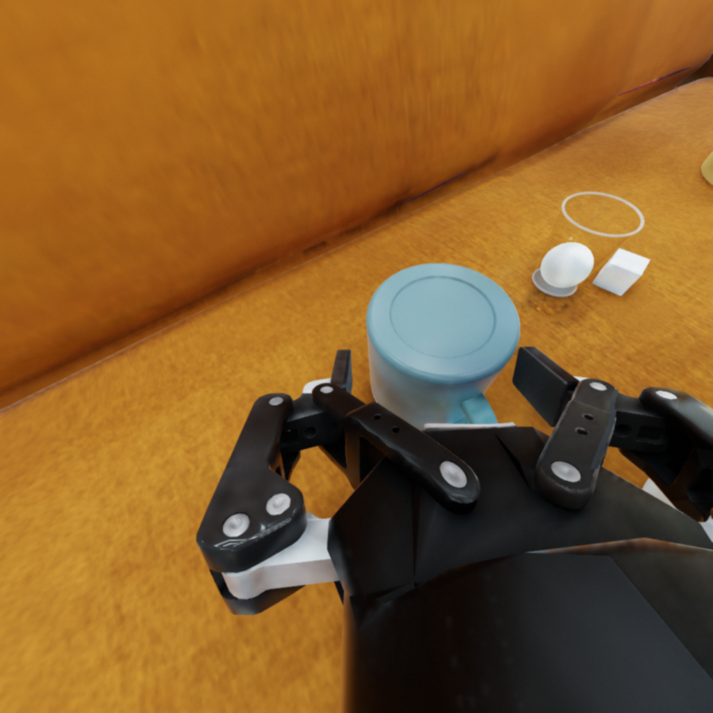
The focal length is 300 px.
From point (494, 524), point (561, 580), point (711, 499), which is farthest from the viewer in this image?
point (711, 499)

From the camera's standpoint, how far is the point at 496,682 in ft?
0.096

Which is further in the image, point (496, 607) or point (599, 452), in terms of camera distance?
point (599, 452)

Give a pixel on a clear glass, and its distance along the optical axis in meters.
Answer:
(604, 229), 0.239 meters

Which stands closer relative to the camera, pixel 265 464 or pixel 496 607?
pixel 496 607

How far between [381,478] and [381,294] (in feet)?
0.373

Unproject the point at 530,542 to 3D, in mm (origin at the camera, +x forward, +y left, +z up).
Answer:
(61, -36, -38)

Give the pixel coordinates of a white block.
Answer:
(612,275)

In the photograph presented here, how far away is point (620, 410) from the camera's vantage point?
0.338 ft

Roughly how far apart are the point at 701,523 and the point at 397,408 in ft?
0.435

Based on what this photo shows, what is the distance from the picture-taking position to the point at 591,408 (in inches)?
3.60

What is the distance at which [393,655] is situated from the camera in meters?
0.038

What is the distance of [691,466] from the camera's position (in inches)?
3.42

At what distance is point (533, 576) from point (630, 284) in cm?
31.3

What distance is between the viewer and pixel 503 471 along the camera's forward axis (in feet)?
0.251

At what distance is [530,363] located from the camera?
0.139 m

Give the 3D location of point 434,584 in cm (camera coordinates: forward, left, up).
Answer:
(4.0, -1.1, -3.1)

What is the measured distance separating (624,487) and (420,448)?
5.0 cm

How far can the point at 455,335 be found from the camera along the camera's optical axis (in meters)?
0.153
